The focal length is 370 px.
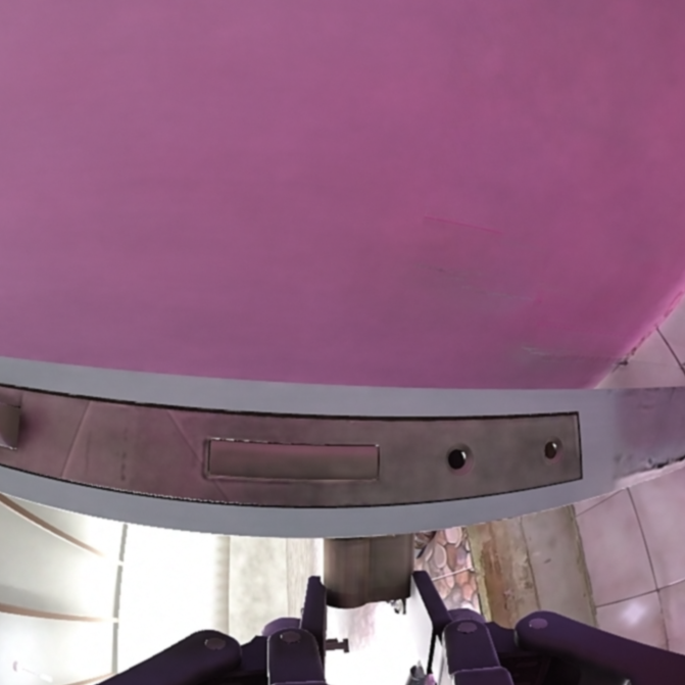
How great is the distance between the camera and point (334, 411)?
8.7cm

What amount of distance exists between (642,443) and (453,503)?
0.292 ft

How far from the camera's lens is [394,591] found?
10.6 centimetres

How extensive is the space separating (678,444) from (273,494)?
0.167 metres

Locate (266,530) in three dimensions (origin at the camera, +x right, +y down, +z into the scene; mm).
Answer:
(-17, 43, 75)

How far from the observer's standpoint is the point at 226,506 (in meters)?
0.075

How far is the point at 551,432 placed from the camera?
97 mm

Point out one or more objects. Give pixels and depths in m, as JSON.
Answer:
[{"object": "mortise lock mechanism", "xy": [194, 449], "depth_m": 0.077}]

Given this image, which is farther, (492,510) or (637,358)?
(637,358)

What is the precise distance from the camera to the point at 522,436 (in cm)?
9.5

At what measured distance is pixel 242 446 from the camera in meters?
0.080

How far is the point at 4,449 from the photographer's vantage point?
0.211 ft

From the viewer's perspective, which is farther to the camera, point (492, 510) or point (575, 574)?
point (575, 574)

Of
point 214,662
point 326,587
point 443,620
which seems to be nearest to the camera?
point 214,662

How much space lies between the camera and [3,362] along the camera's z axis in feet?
0.232

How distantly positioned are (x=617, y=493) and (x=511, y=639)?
40.22 inches

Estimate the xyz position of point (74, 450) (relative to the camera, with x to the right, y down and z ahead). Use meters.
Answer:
(-0.065, 0.026, 0.070)
